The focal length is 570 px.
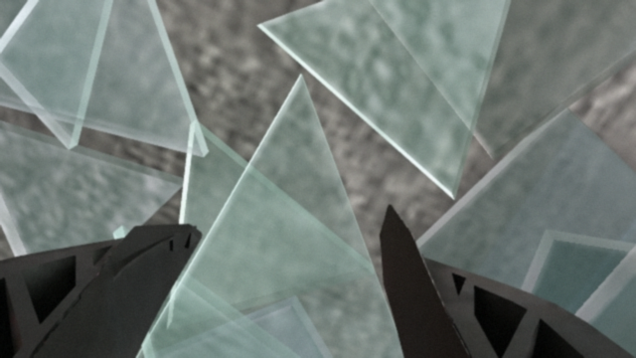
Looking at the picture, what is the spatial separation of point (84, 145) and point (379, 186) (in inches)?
2.89

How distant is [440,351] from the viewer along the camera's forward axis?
0.082m

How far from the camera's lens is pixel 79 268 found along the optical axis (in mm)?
85

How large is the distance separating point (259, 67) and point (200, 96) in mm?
16

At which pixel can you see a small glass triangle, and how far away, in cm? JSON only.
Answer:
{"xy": [425, 52], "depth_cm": 11.9}

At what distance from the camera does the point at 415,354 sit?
96 millimetres

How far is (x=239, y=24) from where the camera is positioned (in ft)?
0.425

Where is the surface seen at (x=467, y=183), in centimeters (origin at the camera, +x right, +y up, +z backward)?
(3.6, -0.1, -13.8)

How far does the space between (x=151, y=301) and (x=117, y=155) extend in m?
0.052

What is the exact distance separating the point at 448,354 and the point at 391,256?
39 mm

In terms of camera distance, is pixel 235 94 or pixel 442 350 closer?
pixel 442 350

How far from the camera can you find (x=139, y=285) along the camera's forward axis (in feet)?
0.318

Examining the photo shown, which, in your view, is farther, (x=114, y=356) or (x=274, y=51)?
(x=274, y=51)

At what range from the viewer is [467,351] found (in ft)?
0.238

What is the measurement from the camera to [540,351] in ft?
0.268

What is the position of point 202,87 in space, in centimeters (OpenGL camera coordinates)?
(-2.7, 2.2, -13.5)

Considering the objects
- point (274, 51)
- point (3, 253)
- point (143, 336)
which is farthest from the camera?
point (3, 253)

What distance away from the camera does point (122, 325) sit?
0.092 meters
